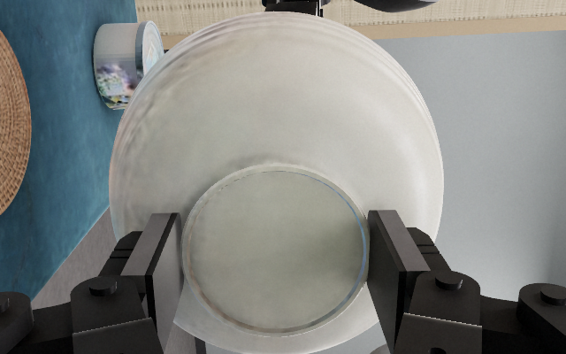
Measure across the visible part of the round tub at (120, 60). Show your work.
True size ≈ 10.2 cm
Edges: (113, 109), (117, 23)
Apparent size = √((117 − 113)² + (109 − 23)²) = 86 px
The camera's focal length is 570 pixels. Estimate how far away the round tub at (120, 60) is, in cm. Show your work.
Distance = focal length × true size / apparent size = 570 × 10.2 / 86 = 67.6 cm
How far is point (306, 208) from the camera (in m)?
0.149
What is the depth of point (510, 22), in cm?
128.6
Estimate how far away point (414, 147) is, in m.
0.163
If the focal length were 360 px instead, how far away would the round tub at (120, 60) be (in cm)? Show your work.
Distance = focal length × true size / apparent size = 360 × 10.2 / 86 = 42.7 cm
